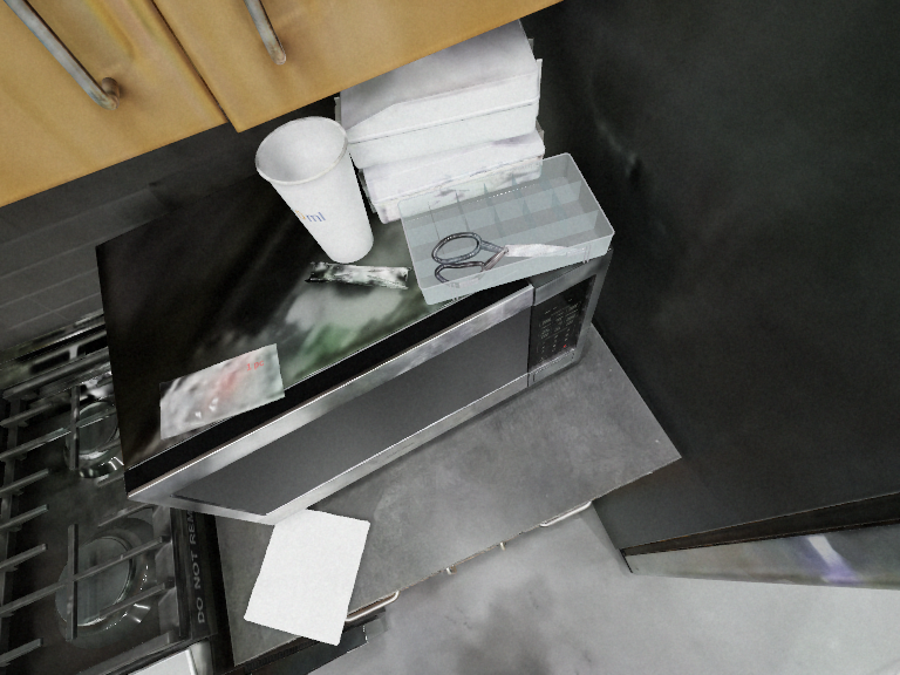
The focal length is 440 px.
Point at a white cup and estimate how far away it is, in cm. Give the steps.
Position in the image: (322, 202)
Opposite edges: (295, 213), (352, 165)
Size in pixels = √((352 − 295)² + (213 − 165)²) = 75 px
Real size ≈ 7.2 cm
Distance = focal length × real size / size in pixels = 440 × 7.2 / 75 = 42.2 cm
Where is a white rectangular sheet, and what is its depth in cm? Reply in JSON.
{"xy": [285, 587], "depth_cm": 64.0}
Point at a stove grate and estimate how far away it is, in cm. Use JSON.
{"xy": [169, 612], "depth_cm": 57.1}
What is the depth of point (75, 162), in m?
0.322
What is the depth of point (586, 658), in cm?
124.0
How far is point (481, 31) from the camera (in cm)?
34.9
